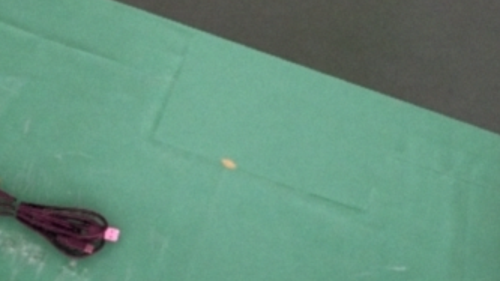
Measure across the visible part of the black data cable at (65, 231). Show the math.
Physical size ≈ 9.0 cm
Edges: (25, 226), (116, 239)
Size in the image = √((116 - 25)² + (239 - 226)²) = 92 px
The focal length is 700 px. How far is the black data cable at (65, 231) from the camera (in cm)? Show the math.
Distance = focal length · physical size / size in the image = 700 · 9.0 / 92 = 68.5 cm
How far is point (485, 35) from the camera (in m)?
2.15
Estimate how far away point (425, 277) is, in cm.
72.1
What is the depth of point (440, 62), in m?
2.03
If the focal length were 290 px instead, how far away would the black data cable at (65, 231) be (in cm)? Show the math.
Distance = focal length · physical size / size in the image = 290 · 9.0 / 92 = 28.4 cm
